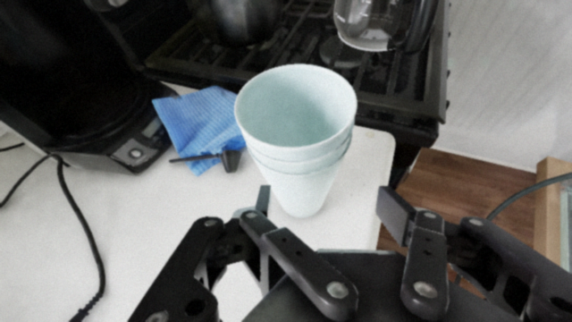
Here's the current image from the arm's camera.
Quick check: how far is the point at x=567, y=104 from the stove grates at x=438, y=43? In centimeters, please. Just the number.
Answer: 107.8
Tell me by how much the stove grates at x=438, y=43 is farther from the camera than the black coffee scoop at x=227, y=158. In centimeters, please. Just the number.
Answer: 9.4
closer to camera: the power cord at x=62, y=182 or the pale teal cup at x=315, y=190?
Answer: pale teal cup
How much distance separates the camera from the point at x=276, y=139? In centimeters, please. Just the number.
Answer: 24.8
